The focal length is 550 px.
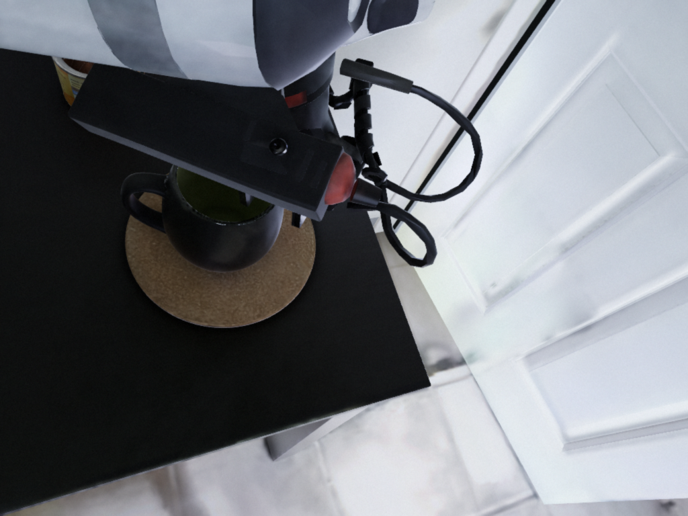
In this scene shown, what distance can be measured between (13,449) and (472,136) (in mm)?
418

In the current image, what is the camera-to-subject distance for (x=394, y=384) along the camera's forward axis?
0.53 metres

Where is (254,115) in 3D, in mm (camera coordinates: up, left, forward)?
(67, 42, 257)

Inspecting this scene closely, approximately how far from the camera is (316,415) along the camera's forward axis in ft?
1.64

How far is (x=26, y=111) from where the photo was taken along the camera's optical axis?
559mm

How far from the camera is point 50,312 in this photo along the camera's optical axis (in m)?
0.48

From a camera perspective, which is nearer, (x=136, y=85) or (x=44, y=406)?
(x=136, y=85)

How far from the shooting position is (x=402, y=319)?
1.847 feet

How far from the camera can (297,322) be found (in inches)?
21.01

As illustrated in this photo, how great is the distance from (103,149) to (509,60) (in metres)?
0.69

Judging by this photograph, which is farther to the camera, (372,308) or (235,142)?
(372,308)

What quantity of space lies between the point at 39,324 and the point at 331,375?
262 mm

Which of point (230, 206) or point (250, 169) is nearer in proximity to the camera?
point (250, 169)

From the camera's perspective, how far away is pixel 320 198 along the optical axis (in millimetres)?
248

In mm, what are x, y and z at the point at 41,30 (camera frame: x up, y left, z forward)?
(66, 87, 158)

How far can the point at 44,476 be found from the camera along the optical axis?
428 mm

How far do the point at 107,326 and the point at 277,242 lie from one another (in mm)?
176

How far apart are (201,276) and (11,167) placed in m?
0.21

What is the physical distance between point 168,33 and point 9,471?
0.41m

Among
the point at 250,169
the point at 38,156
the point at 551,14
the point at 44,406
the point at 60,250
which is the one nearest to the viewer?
the point at 250,169

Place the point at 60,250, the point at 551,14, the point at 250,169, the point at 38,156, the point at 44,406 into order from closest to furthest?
the point at 250,169, the point at 44,406, the point at 60,250, the point at 38,156, the point at 551,14

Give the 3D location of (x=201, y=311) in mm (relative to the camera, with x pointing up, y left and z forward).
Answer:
(-49, 131, 505)

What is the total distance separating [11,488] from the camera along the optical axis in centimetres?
42.0
